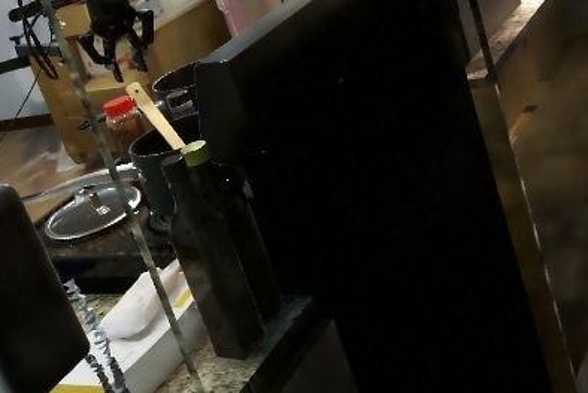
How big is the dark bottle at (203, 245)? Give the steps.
Real size ≈ 24.2 cm
Endpoints: (180, 182), (245, 359)
Size in pixels = sqrt((245 - 180)^2 + (359 - 182)^2) = 189 px
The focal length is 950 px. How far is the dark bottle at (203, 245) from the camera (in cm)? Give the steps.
Depth = focal length * real size / size in pixels = 950 * 24.2 / 189 = 121.6 cm
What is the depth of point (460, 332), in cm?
173.7
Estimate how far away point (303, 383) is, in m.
1.220
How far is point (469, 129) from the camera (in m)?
1.879
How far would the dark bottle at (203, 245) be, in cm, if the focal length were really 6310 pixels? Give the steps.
Depth = focal length * real size / size in pixels = 6310 * 24.2 / 189 = 807.9 cm
